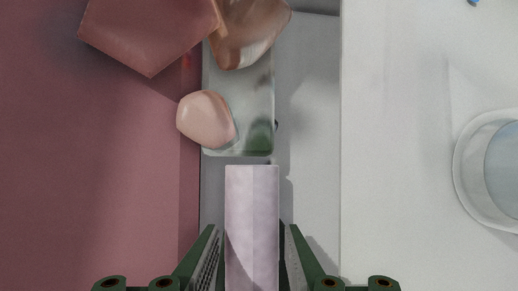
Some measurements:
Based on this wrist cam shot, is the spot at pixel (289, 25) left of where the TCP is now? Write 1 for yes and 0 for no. 0
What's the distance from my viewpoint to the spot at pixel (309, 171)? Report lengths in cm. Approximately 24.1 centimetres.
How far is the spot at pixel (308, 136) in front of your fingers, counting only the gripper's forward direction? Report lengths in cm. Approximately 6.6 centimetres.
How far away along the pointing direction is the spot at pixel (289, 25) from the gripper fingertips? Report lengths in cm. Approximately 7.3 centimetres.
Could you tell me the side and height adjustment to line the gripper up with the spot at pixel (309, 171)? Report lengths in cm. Right: 4.8 centimetres and up: 3.7 centimetres.
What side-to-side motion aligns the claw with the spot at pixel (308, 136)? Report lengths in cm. Right: 4.8 centimetres.
